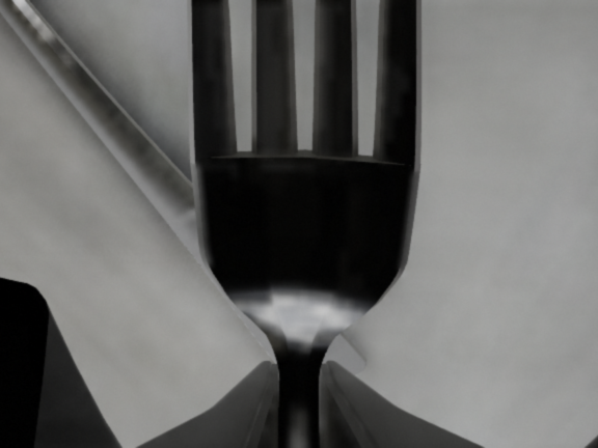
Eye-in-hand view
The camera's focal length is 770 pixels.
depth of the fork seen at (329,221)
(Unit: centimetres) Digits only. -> 10.8
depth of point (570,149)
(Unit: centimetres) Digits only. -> 17.7
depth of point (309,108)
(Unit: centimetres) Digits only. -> 17.3
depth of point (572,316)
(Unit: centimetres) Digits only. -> 19.2
